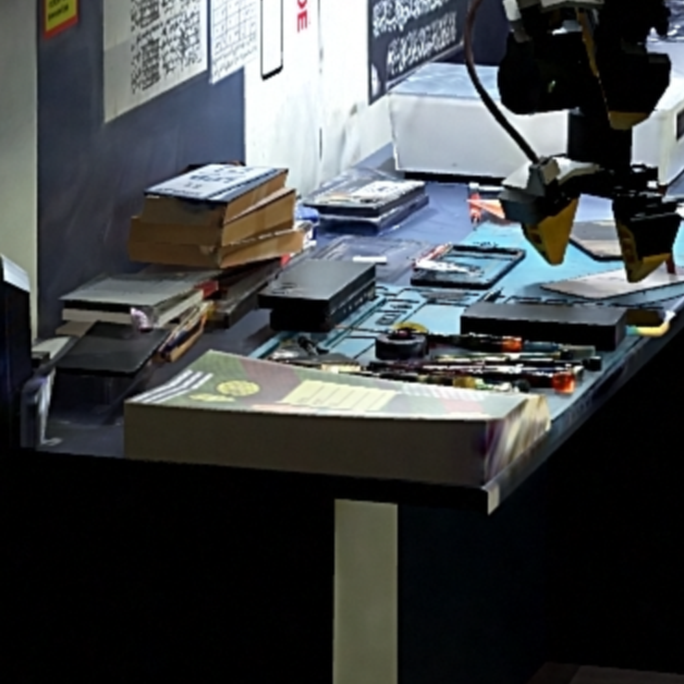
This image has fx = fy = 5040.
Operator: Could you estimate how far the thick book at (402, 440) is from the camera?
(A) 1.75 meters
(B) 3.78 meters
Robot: B
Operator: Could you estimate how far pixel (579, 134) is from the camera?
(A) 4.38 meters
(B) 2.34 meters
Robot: A
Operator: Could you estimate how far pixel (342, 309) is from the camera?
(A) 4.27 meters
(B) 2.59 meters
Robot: A
